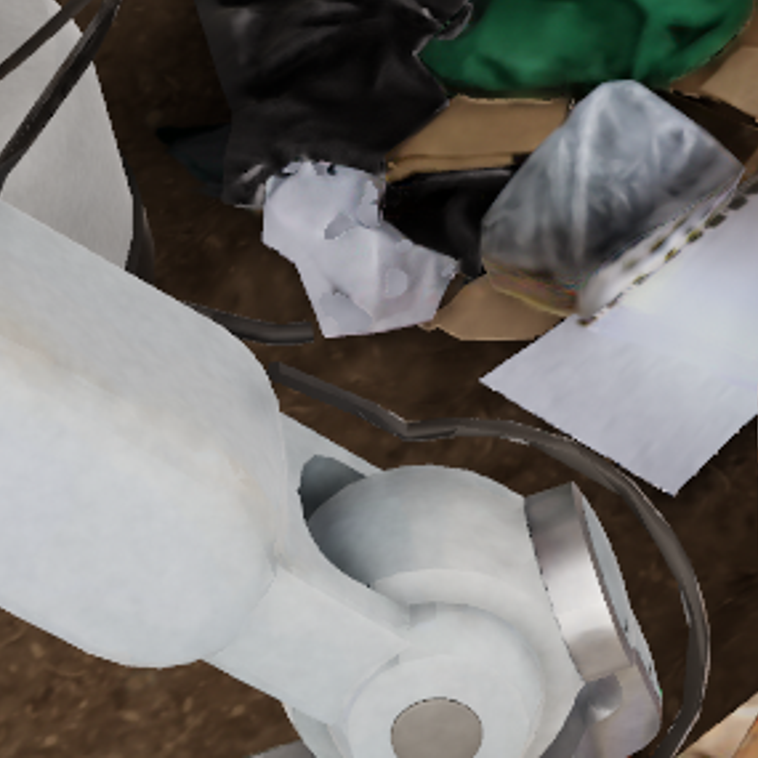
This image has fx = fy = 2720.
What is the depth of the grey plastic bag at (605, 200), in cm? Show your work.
Physical size ≈ 15.6 cm
Edge pixels: (512, 295), (688, 118)
Apparent size = √((688 - 512)² + (295 - 118)²) = 250 px
Distance = focal length × physical size / apparent size = 2720 × 15.6 / 250 = 169.7 cm
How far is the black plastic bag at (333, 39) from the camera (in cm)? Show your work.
Physical size ≈ 15.6 cm
Edge pixels: (202, 25), (422, 50)
Apparent size = √((422 - 202)² + (50 - 25)²) = 221 px
Distance = focal length × physical size / apparent size = 2720 × 15.6 / 221 = 192.0 cm
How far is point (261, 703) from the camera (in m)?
1.500
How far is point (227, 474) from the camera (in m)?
0.742
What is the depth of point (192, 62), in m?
1.880
